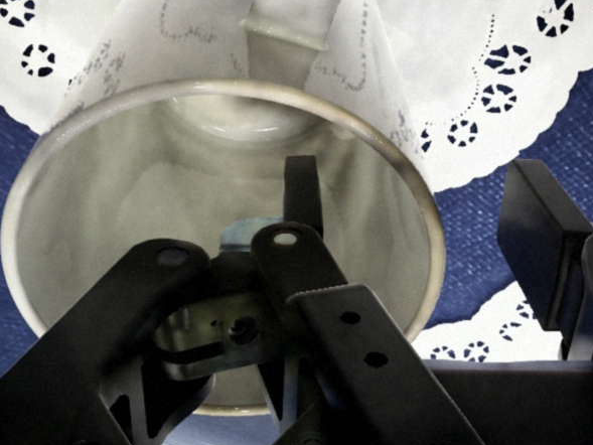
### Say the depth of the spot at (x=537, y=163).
16.3 centimetres or so.

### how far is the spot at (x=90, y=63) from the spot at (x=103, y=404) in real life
Just about 8.7 centimetres.

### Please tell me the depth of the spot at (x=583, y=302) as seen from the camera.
It's 12.1 centimetres away.

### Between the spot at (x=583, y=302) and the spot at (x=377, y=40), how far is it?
My estimate is 8.5 centimetres.

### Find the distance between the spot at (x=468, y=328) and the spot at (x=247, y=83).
Around 23.5 centimetres.

